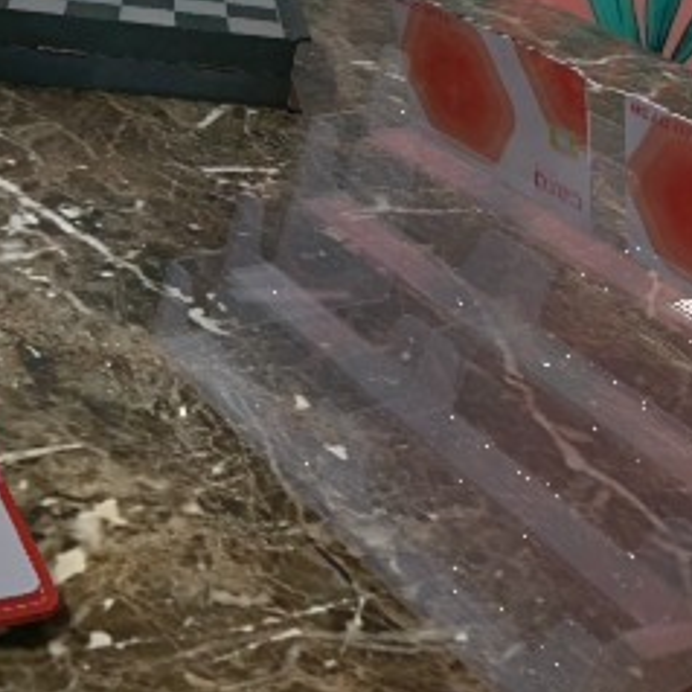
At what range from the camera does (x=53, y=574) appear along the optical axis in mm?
290

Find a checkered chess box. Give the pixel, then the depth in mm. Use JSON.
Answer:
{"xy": [132, 21], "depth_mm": 590}

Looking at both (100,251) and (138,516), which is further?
(100,251)

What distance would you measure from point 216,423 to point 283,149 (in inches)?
9.67

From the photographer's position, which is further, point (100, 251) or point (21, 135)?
point (21, 135)

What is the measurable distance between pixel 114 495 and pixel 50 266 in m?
0.142

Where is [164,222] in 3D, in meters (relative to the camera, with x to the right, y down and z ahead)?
(-0.076, -0.051, 0.485)

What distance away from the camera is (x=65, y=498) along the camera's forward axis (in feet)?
1.042

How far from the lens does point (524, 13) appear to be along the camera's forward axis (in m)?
0.891

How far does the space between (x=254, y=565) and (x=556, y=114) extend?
15.2 centimetres

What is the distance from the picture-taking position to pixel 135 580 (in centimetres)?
29.4

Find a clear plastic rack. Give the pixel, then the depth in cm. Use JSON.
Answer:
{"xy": [623, 536], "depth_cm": 30.0}

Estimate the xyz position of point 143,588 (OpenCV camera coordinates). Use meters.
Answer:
(-0.052, 0.062, 0.291)

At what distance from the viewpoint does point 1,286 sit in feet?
1.366

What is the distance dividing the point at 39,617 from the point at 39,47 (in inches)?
15.49

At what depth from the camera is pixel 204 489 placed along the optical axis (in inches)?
13.08

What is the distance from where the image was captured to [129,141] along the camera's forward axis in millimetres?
557

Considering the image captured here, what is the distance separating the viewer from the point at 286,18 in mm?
637
